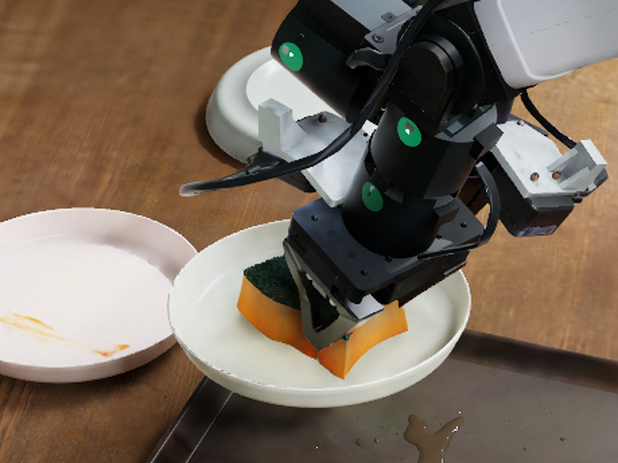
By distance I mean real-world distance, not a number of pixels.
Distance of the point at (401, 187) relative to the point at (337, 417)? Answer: 0.25 m
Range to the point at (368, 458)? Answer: 1.50 m
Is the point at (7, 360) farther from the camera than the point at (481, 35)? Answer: Yes
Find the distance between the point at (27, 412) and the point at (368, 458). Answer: 0.22 m
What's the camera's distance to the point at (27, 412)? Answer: 1.55 m
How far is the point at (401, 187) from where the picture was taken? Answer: 1.33 m
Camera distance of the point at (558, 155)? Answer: 1.46 m
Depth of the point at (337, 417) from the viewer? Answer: 1.53 m
